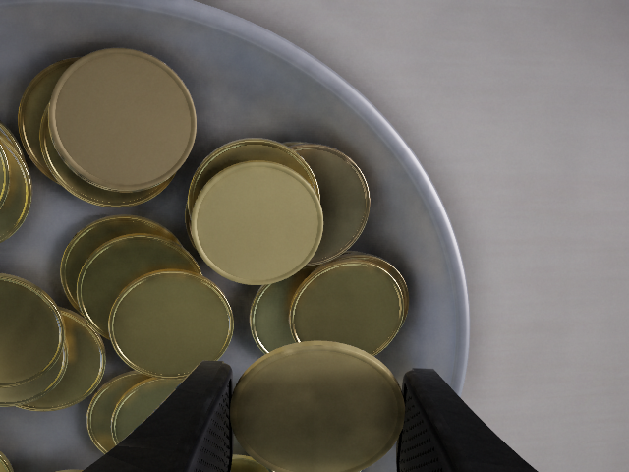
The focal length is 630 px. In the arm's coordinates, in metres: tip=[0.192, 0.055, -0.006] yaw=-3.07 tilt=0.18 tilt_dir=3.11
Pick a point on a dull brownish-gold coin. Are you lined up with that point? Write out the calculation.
Dull brownish-gold coin: at (127, 129)
Spot straight below the gripper: (281, 283)
Offset right in the image ≈ -0.039 m
Offset up in the image ≈ 0.044 m
Image right, in the arm's axes = (cos(yaw), sin(yaw)) = (cos(-3.07), sin(-3.07)) = (-0.997, -0.072)
Image up, in the arm's axes = (-sin(yaw), cos(yaw)) = (0.072, -0.997)
Move = offset right · image right + offset up · image up = -0.039 · (-0.997, -0.072) + 0.044 · (0.072, -0.997) = (0.042, -0.041) m
New position = tip + move = (0.192, 0.055) + (0.042, -0.041) = (0.234, 0.014) m
Distance to move = √(0.042² + (-0.041)²) = 0.059 m
Lined up (within 0.02 m)? 0.059 ≥ 0.02, so no
